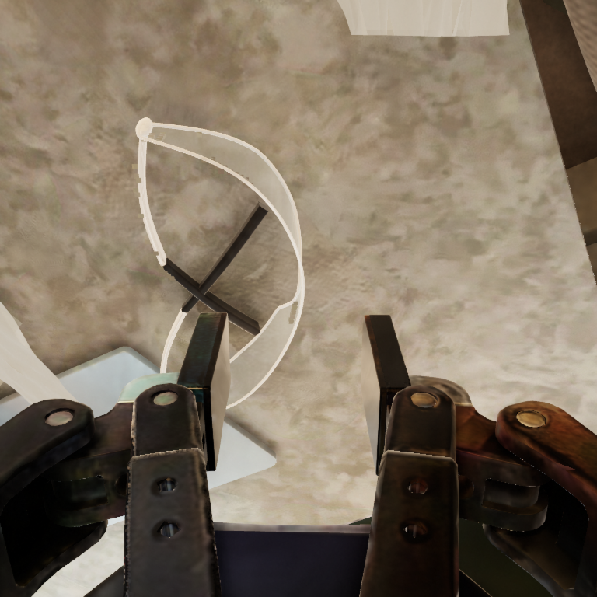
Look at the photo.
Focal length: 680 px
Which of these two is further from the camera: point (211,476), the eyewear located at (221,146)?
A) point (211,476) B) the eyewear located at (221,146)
A
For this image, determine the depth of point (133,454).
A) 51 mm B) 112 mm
B
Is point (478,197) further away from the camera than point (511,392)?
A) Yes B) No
B
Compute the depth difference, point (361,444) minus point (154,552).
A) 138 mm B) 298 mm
B
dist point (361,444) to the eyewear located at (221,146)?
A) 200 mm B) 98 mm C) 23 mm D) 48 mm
A
